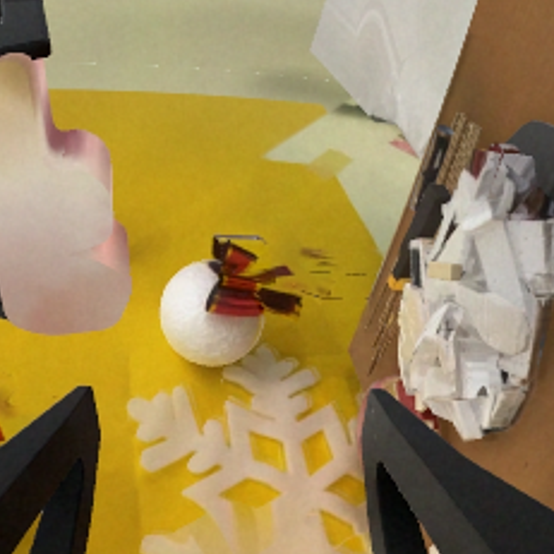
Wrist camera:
Input: Quick one: is the white foam ball @ (205, 308) under 4 centimeters wide? Write 1 for yes and 0 for no.
Output: 0
Input: Can you measure the white scrap @ (459, 243) to the white foam ball @ (205, 308)?
Output: 23.9 centimeters
Input: Depth reading at the white scrap @ (459, 243)?
Output: 34.7 centimeters
Input: I'd like the distance from the camera to the white foam ball @ (205, 308).
Output: 51.7 centimeters
